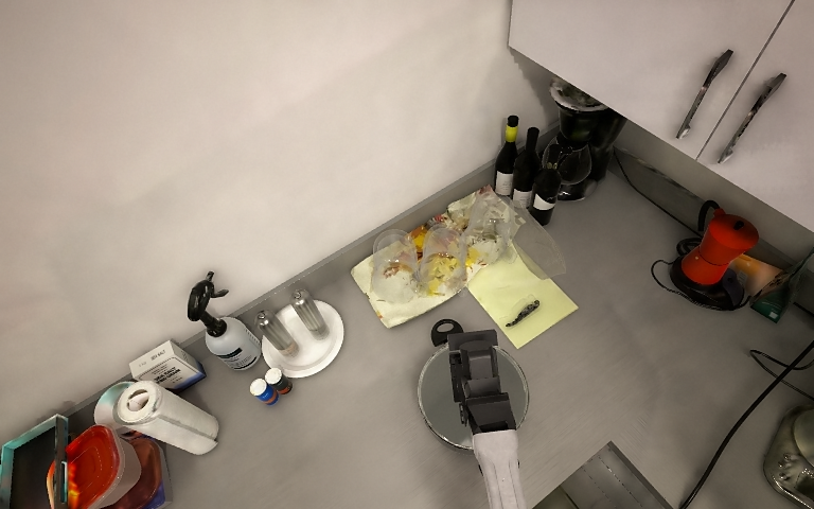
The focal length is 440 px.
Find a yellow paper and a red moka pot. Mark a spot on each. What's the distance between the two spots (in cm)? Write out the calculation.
Yellow paper: at (514, 285), depth ≈ 125.7 cm
Red moka pot: at (707, 262), depth ≈ 110.5 cm
Difference across the image ≈ 45.1 cm
Depth difference = 125.7 − 110.5 = 15.2 cm
Distance = √(difference across the image² + depth difference²) = √(45.1² + 15.2²) = 47.6 cm
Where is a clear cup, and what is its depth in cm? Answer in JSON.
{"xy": [394, 257], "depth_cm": 109.8}
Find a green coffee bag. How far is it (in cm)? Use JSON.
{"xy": [794, 276], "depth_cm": 102.3}
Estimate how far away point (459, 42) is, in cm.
100.8
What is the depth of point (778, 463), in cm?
93.5
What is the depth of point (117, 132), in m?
0.720
